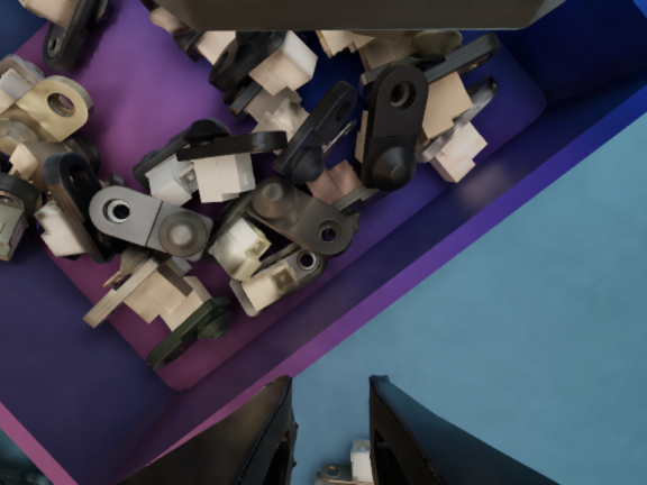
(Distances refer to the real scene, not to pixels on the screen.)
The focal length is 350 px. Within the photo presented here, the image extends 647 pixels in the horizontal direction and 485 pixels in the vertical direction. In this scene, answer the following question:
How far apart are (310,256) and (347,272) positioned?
0.074 feet

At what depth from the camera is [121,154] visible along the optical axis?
176mm

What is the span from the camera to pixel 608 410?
0.590ft

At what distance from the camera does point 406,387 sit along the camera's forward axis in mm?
184

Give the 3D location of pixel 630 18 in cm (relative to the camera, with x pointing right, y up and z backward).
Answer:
(9.6, 7.0, -11.0)

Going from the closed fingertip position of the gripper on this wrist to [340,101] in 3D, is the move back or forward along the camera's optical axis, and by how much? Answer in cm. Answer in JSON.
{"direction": "forward", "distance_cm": 4.4}

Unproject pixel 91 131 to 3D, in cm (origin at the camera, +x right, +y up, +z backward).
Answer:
(-11.5, 5.5, -17.6)

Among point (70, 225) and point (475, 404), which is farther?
point (475, 404)

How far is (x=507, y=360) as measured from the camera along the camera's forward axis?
18.0 centimetres

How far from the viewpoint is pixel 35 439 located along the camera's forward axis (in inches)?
5.00

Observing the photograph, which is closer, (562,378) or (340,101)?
(340,101)

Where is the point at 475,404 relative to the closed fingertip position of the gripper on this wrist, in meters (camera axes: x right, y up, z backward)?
(0.077, -0.042, -0.087)

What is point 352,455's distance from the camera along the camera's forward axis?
17.9 centimetres

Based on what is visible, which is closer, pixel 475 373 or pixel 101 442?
pixel 101 442

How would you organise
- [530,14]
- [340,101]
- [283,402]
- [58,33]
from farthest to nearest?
[58,33] → [340,101] → [283,402] → [530,14]

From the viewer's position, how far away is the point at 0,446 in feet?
0.646

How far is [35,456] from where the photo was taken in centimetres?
12.8

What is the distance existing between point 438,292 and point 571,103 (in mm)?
99

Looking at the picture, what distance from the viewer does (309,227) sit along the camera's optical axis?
0.146 metres

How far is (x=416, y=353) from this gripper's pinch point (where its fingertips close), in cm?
9.9

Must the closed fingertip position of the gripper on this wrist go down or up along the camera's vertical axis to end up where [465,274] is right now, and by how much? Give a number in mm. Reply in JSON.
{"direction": "up", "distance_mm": 26}

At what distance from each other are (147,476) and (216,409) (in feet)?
0.296

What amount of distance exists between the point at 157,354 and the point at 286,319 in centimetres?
6.1

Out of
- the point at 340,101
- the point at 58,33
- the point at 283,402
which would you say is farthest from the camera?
the point at 58,33

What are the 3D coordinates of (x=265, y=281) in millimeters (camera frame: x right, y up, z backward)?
(-24, -16, -146)

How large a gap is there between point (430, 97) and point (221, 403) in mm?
139
